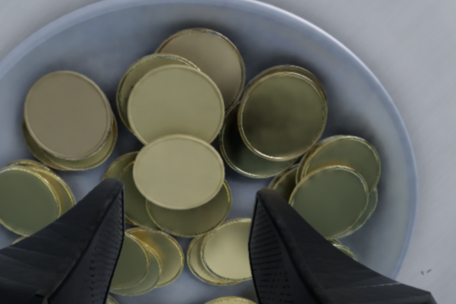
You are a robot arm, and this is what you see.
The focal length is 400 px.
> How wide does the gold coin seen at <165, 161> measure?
About 3.3 cm.
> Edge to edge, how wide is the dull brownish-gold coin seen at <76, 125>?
About 3.4 cm.
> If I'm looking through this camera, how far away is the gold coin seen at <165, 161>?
About 14.3 cm.
